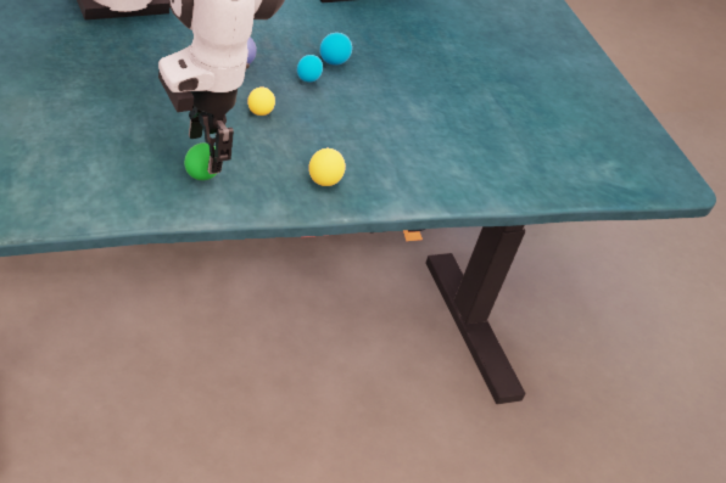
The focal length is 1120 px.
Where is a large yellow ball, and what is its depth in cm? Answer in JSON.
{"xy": [328, 172], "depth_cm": 188.1}
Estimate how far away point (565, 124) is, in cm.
214.7
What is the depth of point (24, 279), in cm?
264.3
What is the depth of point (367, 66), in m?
2.191
